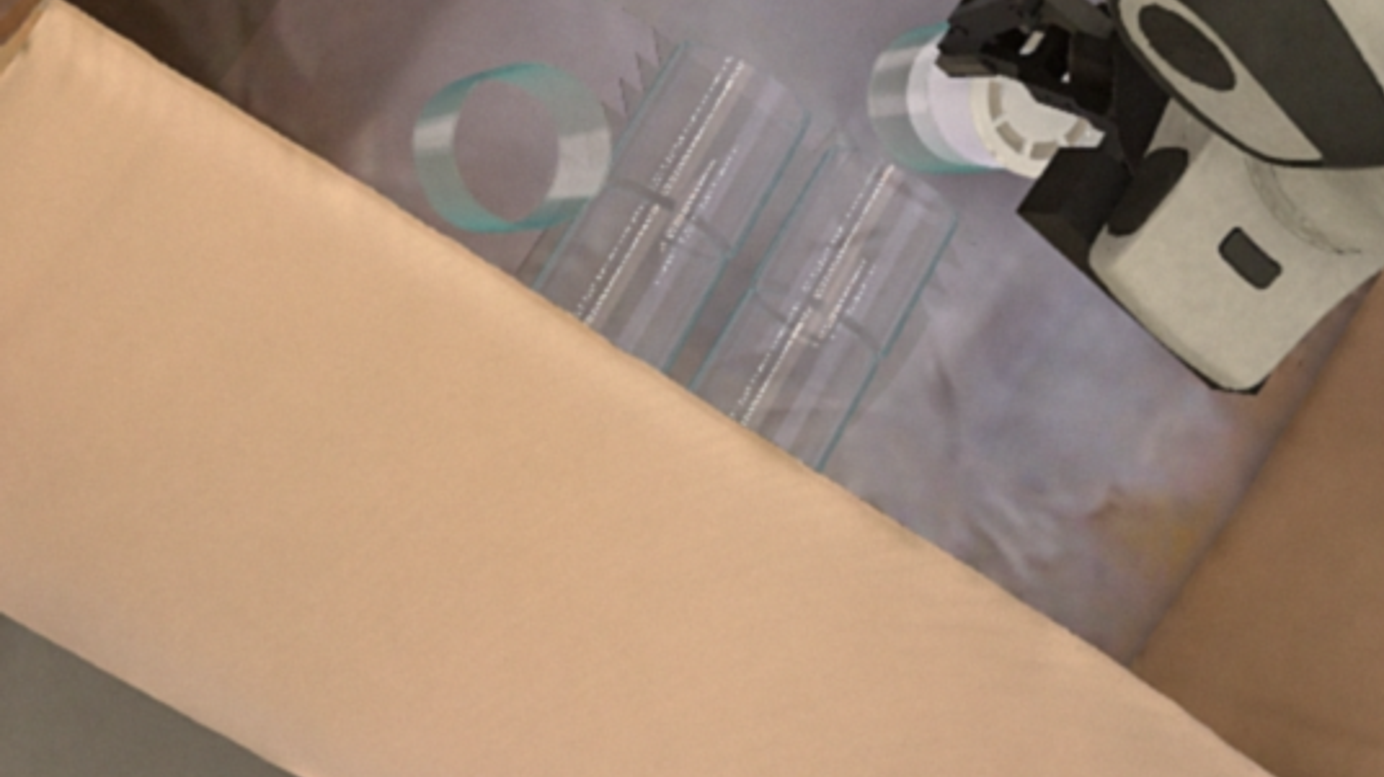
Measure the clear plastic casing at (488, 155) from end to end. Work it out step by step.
True size ~ 6.9 cm
Opposite edges: (415, 174), (609, 126)
Size in the image = sqrt((609 - 415)**2 + (174 - 126)**2) = 200 px
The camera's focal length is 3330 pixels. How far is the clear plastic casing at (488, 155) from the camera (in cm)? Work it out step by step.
Depth = focal length * true size / size in the image = 3330 * 6.9 / 200 = 114.9 cm
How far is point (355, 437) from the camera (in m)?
0.93
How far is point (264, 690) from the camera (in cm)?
95.2
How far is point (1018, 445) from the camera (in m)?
1.25
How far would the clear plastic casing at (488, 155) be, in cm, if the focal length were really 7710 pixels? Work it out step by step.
Depth = focal length * true size / size in the image = 7710 * 6.9 / 200 = 266.0 cm
